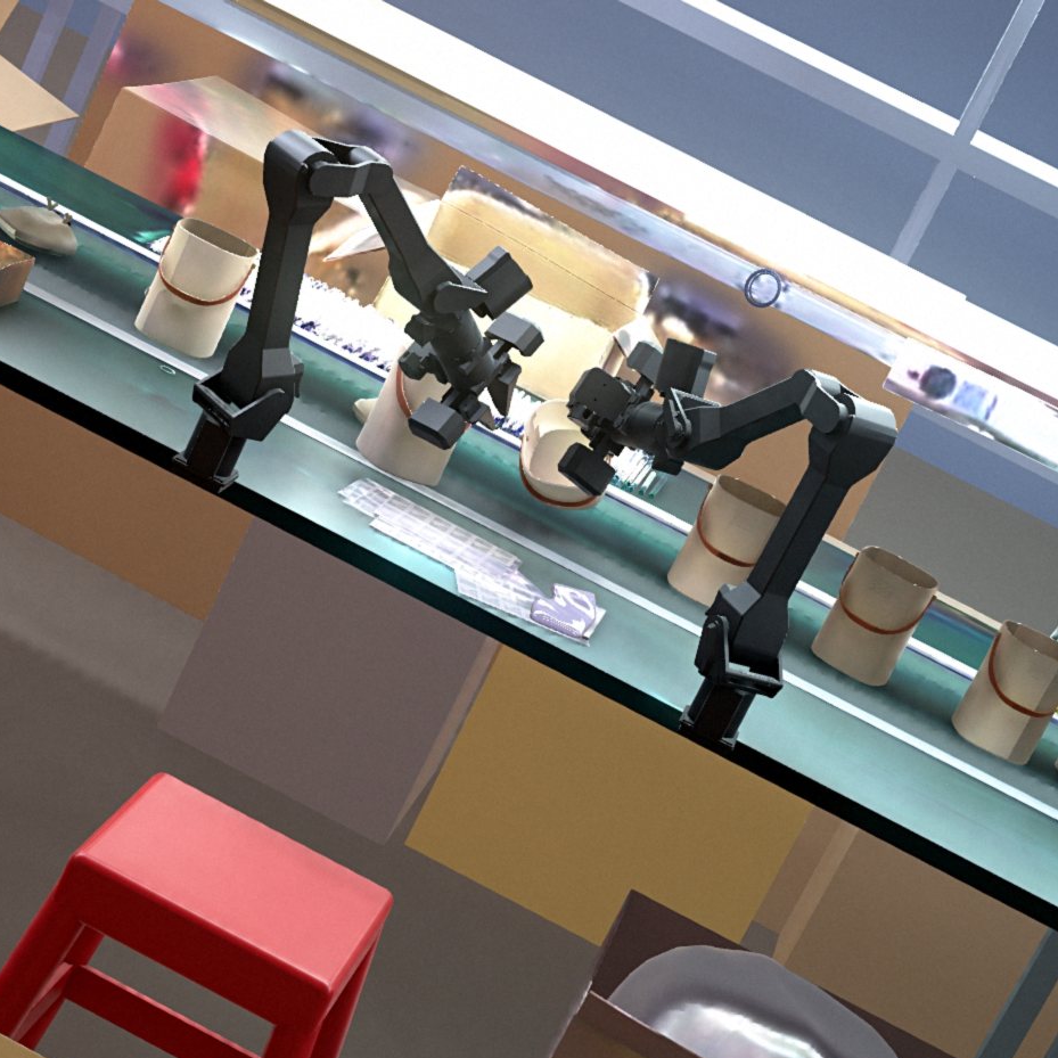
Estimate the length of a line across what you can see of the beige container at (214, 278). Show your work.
Physical span ≈ 10.8 cm
Opposite edges: (158, 270), (233, 307)
Span in the image = sqrt((233 - 158)^2 + (307 - 270)^2) = 84 px
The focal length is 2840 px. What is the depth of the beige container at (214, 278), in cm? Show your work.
Depth = focal length * physical span / span in the image = 2840 * 10.8 / 84 = 365.1 cm
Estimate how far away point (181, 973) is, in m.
2.849
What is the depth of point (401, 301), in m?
4.186
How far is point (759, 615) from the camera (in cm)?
302.9
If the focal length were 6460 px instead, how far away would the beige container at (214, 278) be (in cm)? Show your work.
Depth = focal length * physical span / span in the image = 6460 * 10.8 / 84 = 830.6 cm
